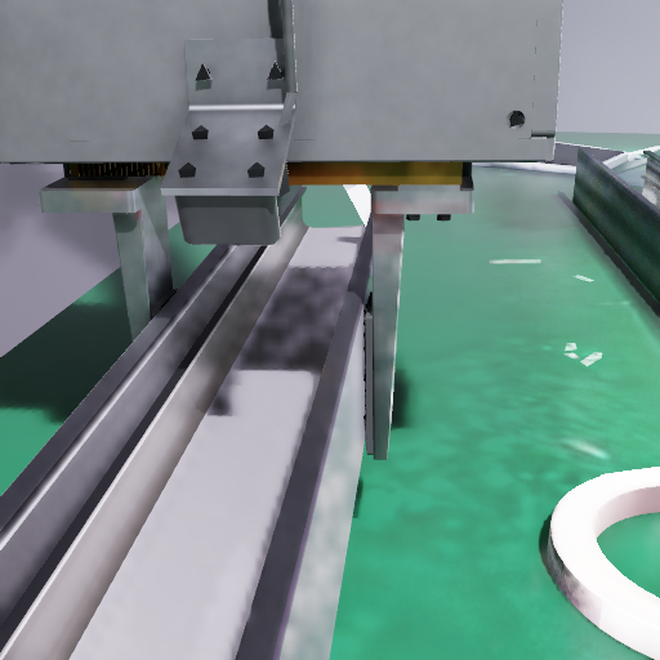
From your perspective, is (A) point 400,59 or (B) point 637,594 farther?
(B) point 637,594

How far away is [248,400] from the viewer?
32.4 cm

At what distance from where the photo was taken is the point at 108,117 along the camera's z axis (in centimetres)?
25.0

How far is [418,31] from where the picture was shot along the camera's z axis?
0.235 metres

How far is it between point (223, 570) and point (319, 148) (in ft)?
0.351

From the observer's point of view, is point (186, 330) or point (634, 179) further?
point (634, 179)

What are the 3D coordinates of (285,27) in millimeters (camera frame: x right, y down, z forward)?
(-11, -71, 229)

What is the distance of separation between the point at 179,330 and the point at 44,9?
3.82 inches

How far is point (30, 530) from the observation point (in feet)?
0.604

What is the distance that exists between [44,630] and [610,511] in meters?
0.196

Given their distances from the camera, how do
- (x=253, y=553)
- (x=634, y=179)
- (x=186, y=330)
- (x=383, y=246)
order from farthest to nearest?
(x=634, y=179)
(x=186, y=330)
(x=383, y=246)
(x=253, y=553)

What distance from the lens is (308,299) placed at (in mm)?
428

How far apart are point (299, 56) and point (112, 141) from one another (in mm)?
54

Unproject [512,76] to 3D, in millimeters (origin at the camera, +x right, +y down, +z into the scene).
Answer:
(44, -62, 237)

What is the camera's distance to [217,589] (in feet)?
0.728

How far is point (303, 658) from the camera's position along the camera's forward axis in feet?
0.514

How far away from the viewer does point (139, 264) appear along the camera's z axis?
0.894 feet

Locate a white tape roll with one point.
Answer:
(572, 522)
